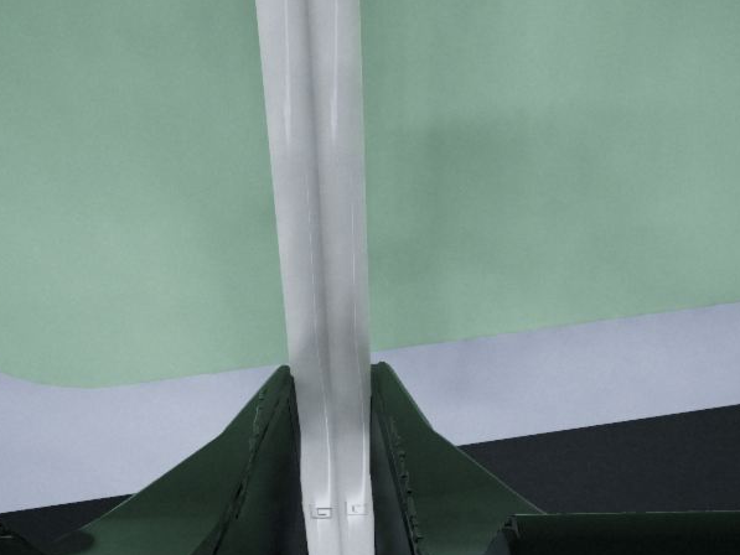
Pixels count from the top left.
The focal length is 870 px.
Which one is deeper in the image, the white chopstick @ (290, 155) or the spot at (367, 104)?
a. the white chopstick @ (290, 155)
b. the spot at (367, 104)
b. the spot at (367, 104)
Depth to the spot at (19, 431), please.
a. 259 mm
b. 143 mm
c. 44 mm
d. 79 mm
a. 259 mm
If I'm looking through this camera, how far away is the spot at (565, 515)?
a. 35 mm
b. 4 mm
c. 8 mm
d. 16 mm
a. 35 mm
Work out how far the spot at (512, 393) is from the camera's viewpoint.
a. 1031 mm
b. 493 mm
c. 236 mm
c. 236 mm
